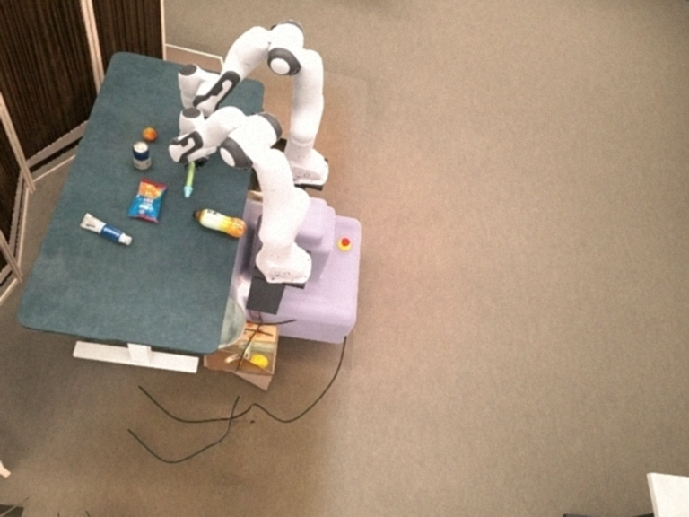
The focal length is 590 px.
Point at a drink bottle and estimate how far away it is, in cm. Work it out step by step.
Pixel: (236, 224)
Endpoints: (197, 214), (243, 230)
Span in pixels = √((243 - 197)² + (230 - 214)²) = 49 px
Actual span ≈ 19.9 cm
Distance from the camera = focal length · actual span / span in pixels = 590 · 19.9 / 49 = 239.6 cm
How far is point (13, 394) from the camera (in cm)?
260.0
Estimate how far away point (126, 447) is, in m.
2.60
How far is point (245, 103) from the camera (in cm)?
278.1
